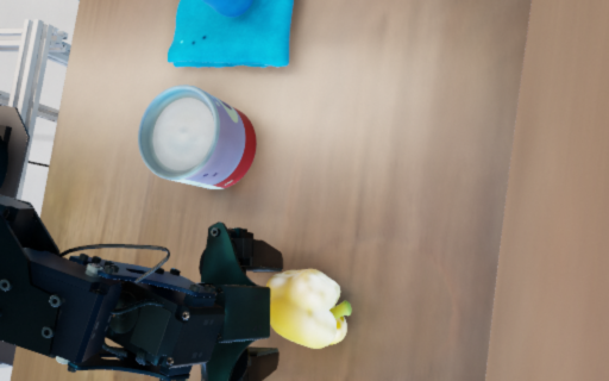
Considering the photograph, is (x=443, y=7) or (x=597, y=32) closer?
(x=597, y=32)

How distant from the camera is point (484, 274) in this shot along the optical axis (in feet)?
1.387

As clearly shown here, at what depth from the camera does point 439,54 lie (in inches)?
17.95

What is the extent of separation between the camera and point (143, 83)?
55.9cm

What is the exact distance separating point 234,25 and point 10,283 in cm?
28.8

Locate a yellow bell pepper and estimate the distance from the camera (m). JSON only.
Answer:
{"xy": [301, 323], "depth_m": 0.417}

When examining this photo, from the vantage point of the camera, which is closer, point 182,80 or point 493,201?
point 493,201

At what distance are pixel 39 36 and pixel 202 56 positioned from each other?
9.79 inches

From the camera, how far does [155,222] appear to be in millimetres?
534

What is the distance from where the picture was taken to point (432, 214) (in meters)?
0.442

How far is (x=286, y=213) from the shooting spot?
487 mm

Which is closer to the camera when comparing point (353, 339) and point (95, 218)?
point (353, 339)

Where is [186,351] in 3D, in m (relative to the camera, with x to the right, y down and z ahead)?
(-0.055, 0.075, 0.320)

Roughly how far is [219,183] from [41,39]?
0.314 metres

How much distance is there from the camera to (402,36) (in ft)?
1.539

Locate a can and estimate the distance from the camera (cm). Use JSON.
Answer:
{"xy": [199, 150], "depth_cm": 46.8}

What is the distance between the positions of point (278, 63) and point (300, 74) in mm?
18

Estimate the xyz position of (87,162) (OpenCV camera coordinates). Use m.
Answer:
(-0.180, -0.023, 0.572)

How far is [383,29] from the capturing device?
476 mm
